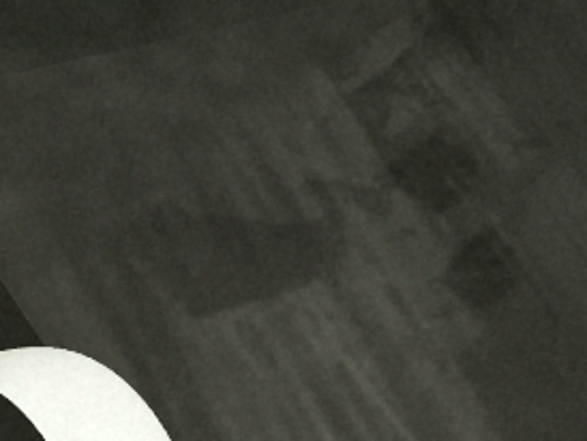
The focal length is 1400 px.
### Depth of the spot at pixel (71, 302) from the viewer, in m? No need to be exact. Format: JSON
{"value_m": 1.4}

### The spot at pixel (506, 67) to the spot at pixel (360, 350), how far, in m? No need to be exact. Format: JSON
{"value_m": 0.5}

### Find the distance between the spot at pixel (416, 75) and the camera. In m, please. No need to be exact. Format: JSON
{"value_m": 1.7}

